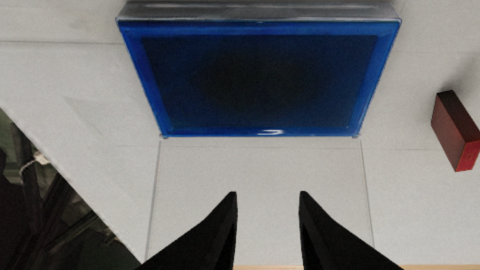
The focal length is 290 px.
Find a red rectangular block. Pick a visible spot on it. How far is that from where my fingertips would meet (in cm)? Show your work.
Where the fingertips would meet: pixel (268, 203), depth ≈ 13.8 cm
Red rectangular block: pixel (469, 142), depth ≈ 16.5 cm
Forward = object depth − fingertip depth = 16.5 − 13.8 = 2.7 cm
Right of the fingertips ≈ 11.4 cm
Down from the fingertips ≈ -2.8 cm
Distance = √(forward² + right² + down²) = √(2.7² + 11.4² + (-2.8)²) = 12.0 cm
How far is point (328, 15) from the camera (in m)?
0.137
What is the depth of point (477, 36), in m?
0.163
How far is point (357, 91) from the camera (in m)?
0.169
